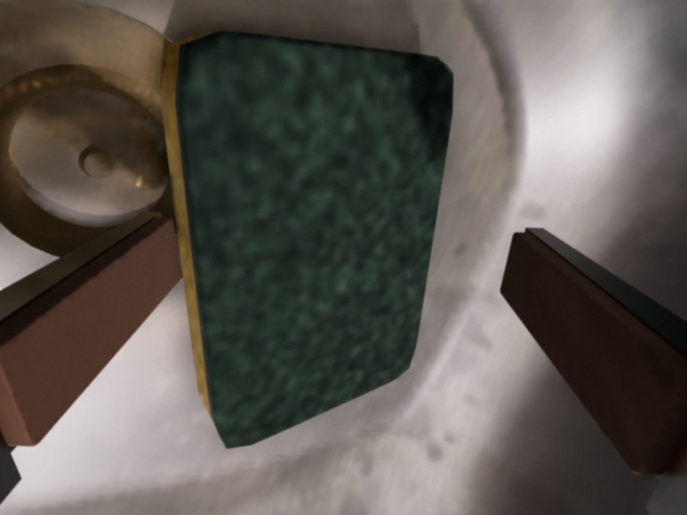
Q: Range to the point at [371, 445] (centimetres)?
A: Around 18.9 cm
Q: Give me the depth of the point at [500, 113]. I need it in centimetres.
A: Around 15.8 cm
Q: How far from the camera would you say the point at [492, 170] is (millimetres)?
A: Around 168 mm
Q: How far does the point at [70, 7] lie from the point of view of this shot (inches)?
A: Around 2.9 in
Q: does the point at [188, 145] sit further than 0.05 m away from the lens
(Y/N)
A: Y
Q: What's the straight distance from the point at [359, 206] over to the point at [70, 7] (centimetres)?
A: Around 7.3 cm
